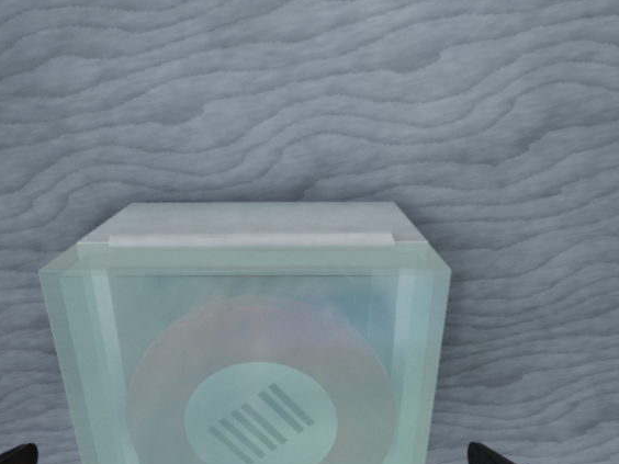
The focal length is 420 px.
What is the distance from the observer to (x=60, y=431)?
145 mm

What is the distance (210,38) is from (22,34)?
48mm

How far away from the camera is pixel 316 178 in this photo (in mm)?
118

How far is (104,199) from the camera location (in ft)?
0.388

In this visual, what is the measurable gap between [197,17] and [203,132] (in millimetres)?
28

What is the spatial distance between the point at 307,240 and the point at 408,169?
46mm

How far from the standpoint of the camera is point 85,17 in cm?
10.3

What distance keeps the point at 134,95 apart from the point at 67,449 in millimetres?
129

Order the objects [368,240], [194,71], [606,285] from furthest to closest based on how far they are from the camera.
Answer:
[606,285], [194,71], [368,240]

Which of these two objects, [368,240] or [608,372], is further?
[608,372]

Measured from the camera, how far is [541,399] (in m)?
0.147

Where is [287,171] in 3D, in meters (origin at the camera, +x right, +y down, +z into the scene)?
(-0.007, -0.017, 0.117)

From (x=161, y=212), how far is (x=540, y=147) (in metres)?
0.105

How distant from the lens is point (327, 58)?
10.8 centimetres

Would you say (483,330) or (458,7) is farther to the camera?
(483,330)

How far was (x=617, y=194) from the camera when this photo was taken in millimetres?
123

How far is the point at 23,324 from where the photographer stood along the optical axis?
0.131 m

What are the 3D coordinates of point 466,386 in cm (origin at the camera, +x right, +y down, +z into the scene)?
(5.4, 5.3, 14.4)

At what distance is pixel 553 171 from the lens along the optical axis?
12.0 centimetres

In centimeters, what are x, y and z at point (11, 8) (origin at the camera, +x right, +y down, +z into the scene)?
(-7.5, -5.6, 10.1)

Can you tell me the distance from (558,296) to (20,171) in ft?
0.542

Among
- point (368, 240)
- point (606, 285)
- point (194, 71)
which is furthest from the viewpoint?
point (606, 285)

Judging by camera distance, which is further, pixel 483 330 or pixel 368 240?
pixel 483 330
